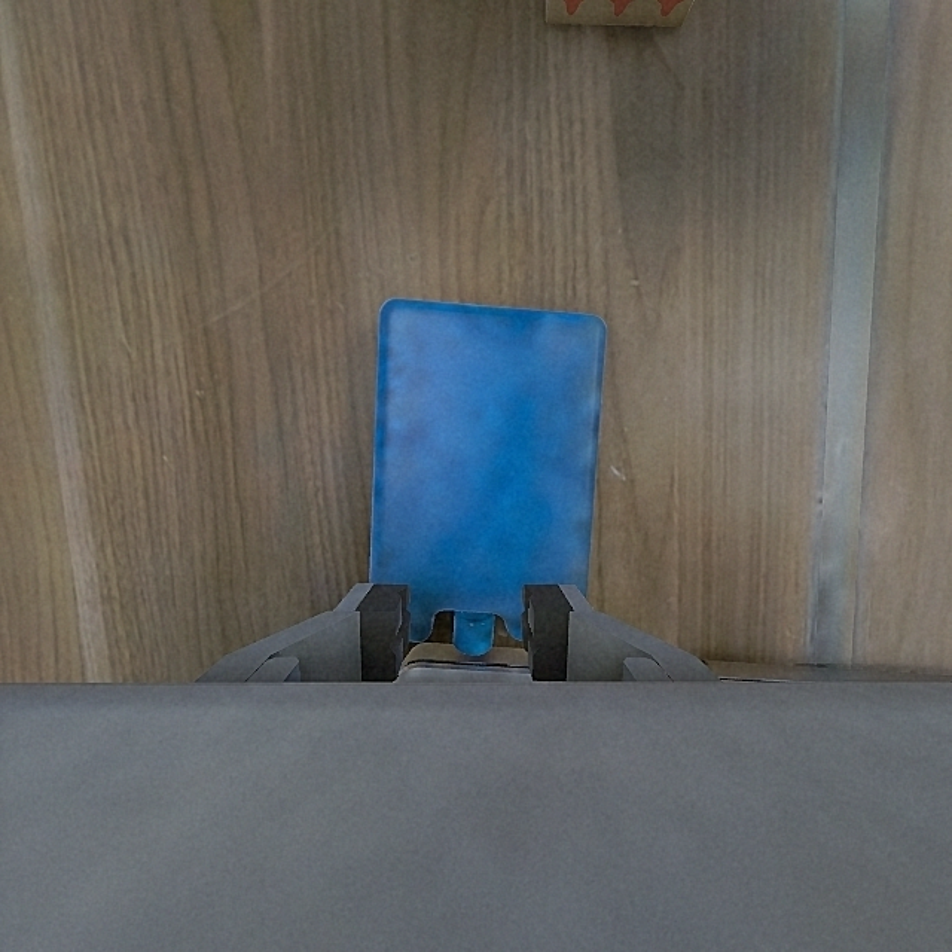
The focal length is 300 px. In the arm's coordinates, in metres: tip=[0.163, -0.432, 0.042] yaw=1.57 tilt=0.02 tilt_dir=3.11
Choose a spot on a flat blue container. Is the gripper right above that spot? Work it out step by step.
Flat blue container: at (472, 531)
Where the gripper would land: (467, 566)
Error right in the picture ≈ 0.002 m
Error up in the picture ≈ 0.015 m
Picture right, in the arm's axes = (cos(yaw), sin(yaw)) = (cos(1.57), sin(1.57)) = (0.001, 1.000)
Picture up, in the arm's axes = (-sin(yaw), cos(yaw)) = (-1.000, 0.001)
Move = error right × picture right + error up × picture up = 0.002 × (0.001, 1.000) + 0.015 × (-1.000, 0.001) = (-0.015, 0.002) m
Target = tip + move = (0.163, -0.432) + (-0.015, 0.002) = (0.148, -0.430) m
Distance to move = √((-0.015)² + 0.002²) = 0.015 m
Lined up (within 0.02 m)? 0.015 < 0.02, so yes
